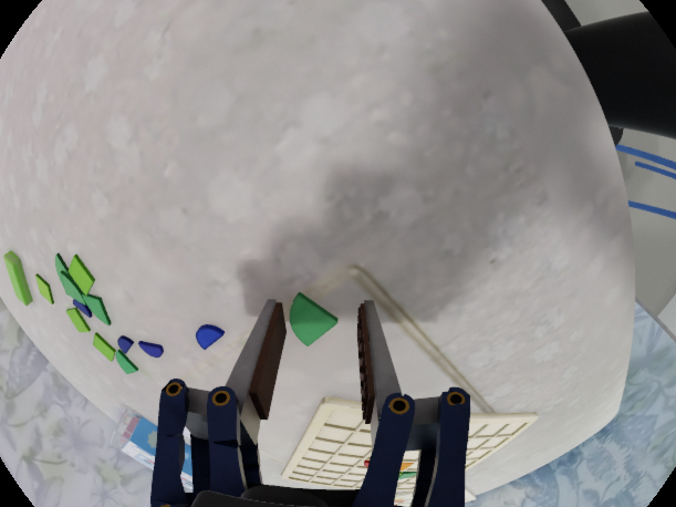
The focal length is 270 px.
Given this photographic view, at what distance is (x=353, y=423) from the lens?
0.183 meters

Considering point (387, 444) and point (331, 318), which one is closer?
point (387, 444)

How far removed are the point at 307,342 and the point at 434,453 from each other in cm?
9.0

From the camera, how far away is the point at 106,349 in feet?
0.574

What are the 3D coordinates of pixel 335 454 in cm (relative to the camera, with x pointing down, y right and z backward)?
(19.0, -0.3, -20.9)

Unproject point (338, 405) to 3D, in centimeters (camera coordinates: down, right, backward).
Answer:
(10.5, 0.0, -16.8)

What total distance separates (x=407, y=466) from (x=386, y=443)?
0.816 ft

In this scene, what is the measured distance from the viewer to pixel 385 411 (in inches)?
2.72

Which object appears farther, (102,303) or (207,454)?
(102,303)

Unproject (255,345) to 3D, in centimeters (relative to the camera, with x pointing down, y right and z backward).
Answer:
(3.6, -3.3, -9.9)

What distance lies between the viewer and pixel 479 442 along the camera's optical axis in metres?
0.204

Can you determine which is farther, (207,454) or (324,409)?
(324,409)

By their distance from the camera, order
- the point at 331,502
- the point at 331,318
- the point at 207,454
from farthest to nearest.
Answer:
the point at 331,318 > the point at 207,454 > the point at 331,502

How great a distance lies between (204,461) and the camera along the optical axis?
2.80 inches

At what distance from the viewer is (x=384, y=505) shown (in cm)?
4.3

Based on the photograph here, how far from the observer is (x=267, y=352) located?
3.85 inches

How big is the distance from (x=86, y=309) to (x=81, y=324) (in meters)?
0.036

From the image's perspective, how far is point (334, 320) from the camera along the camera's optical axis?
137mm

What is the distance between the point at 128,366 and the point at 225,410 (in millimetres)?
202

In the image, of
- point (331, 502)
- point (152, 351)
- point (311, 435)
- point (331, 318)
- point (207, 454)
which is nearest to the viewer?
point (331, 502)

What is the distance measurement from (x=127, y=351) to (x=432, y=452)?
0.231 metres

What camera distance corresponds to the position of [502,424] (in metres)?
0.189
